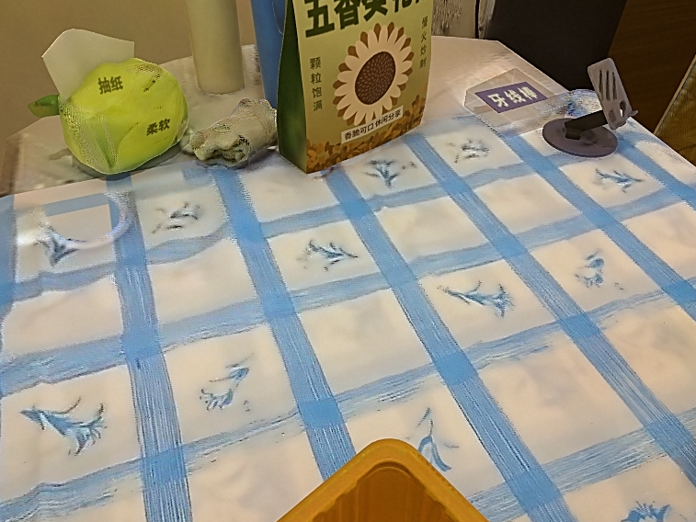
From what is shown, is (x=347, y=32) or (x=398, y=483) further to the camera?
(x=347, y=32)

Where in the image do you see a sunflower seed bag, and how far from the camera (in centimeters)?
(350, 77), 58.1 centimeters

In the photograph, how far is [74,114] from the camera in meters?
0.582

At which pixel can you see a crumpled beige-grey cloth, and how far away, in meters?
(236, 139), 0.620 meters

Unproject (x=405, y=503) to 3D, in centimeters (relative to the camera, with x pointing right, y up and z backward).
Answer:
(3.4, -14.5, -31.3)

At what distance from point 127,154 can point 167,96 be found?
7.9 cm

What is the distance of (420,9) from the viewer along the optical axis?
0.596m

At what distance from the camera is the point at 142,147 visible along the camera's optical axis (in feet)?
2.021

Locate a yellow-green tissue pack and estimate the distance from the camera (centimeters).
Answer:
(98, 118), 58.3 centimeters

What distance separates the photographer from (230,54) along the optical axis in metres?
0.747

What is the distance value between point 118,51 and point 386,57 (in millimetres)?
301

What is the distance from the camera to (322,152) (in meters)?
0.621

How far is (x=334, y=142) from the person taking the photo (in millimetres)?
624

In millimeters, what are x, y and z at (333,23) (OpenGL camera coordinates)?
(-14, 225, -533)

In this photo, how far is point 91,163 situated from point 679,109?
3.310ft

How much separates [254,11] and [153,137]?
191mm

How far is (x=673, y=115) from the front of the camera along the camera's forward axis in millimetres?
1034

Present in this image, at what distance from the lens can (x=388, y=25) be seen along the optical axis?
0.573 meters

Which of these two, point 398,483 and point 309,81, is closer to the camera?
point 398,483

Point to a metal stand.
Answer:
(571, 140)

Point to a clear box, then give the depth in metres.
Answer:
[495,102], 0.705 metres

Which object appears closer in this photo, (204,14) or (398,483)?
(398,483)
